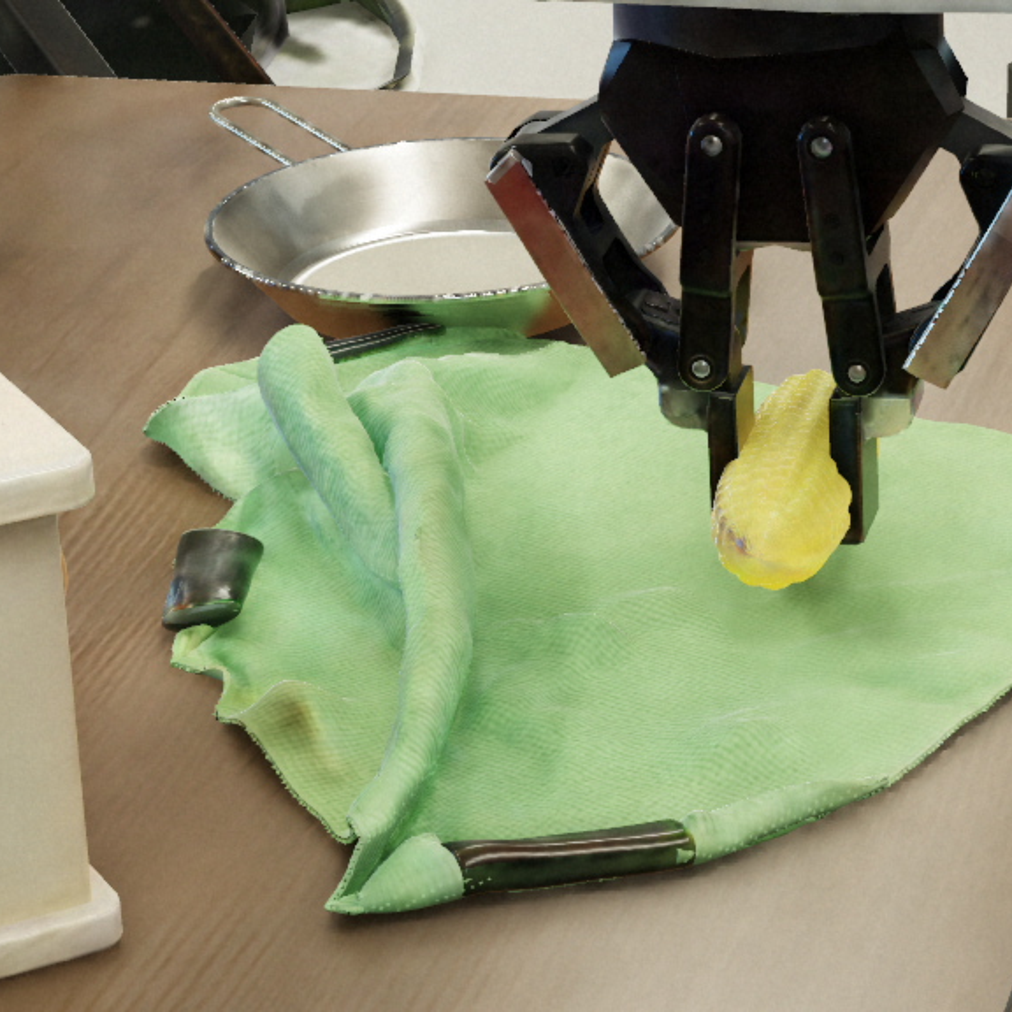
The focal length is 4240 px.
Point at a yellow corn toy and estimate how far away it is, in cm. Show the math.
Position in the image: (772, 540)
Edge pixels: (740, 451), (848, 512)
Size in pixels = √((848 − 740)² + (512 − 451)²) = 124 px
Actual size ≈ 2.9 cm
Distance from the camera = focal length × actual size ÷ size in pixels = 4240 × 2.9 ÷ 124 = 99.2 cm
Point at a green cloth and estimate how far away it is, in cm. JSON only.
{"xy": [366, 621], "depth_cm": 101.4}
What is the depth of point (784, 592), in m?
1.015
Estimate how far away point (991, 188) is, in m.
0.952
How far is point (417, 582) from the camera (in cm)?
95.7
